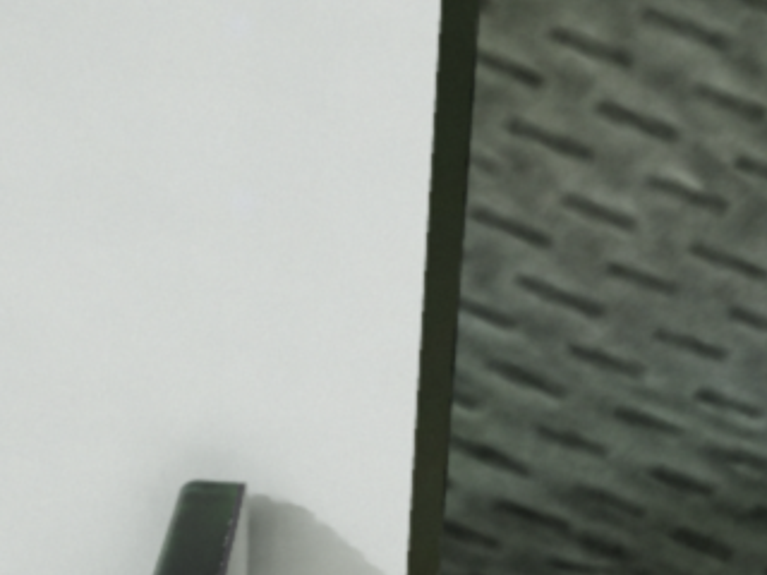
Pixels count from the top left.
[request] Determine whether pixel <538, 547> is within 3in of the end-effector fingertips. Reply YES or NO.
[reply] NO
